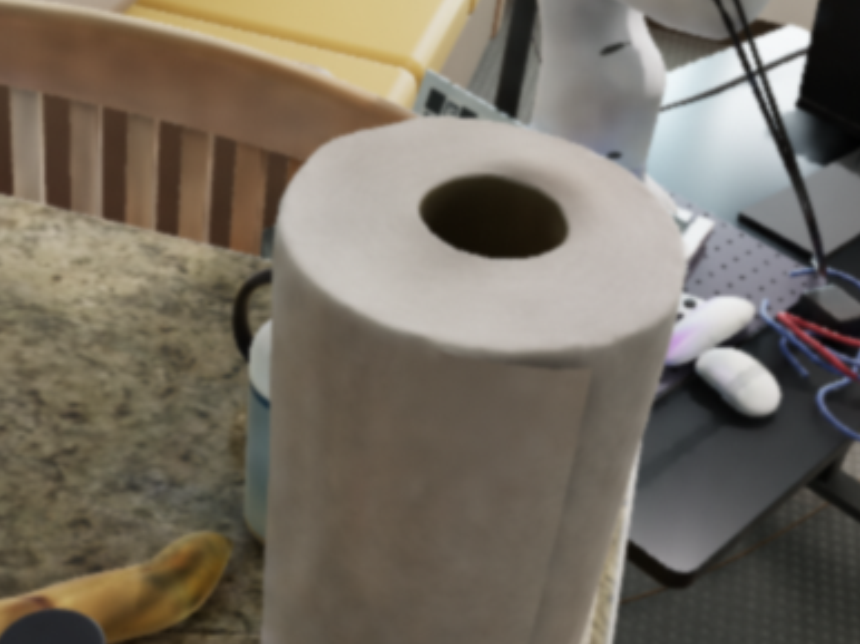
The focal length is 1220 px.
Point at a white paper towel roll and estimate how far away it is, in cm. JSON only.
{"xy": [444, 373], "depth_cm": 35.8}
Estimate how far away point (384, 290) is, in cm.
36.6
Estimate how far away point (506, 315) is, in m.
0.368
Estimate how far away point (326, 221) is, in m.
0.387
